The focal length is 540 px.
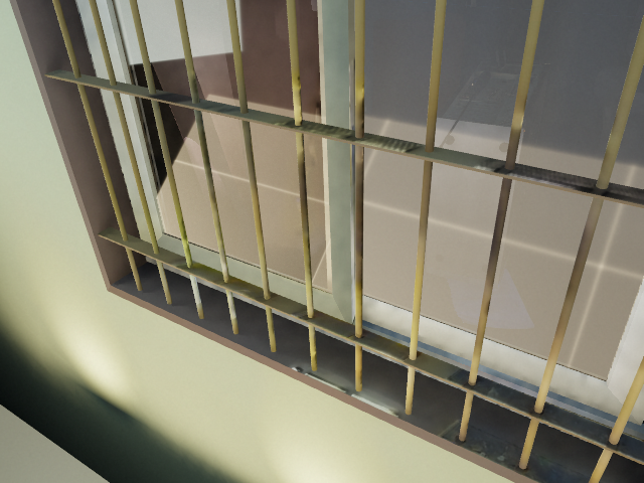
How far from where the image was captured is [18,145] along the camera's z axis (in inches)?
47.87

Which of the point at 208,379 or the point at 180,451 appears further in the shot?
the point at 180,451

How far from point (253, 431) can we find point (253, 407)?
0.316 ft

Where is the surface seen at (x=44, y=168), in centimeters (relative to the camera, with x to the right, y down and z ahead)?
(-61.8, -16.3, 120.4)

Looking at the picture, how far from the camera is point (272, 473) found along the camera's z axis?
1.345 m

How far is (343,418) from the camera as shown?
1.053 m

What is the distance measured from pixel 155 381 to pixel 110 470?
2.994 feet

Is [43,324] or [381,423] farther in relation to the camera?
[43,324]

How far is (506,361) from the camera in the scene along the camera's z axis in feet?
3.132

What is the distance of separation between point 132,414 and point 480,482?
1141 millimetres

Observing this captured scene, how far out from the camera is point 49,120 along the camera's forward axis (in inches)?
43.07

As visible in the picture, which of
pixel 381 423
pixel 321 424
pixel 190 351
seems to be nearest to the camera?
pixel 381 423

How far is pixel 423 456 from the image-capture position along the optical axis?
976 millimetres

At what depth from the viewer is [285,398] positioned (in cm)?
113.6

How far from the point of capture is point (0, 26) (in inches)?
40.36

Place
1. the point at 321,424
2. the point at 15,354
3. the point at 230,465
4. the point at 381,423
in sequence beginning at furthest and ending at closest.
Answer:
1. the point at 15,354
2. the point at 230,465
3. the point at 321,424
4. the point at 381,423

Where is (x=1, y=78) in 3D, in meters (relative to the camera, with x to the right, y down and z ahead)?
(-0.662, -0.336, 1.116)

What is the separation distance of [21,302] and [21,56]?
94.4 centimetres

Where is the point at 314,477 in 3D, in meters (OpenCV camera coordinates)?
(-0.017, 0.540, 1.237)

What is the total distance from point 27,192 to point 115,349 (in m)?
0.478

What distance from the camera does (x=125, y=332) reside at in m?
1.402

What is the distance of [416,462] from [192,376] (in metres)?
0.590

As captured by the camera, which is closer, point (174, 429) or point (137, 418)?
point (174, 429)
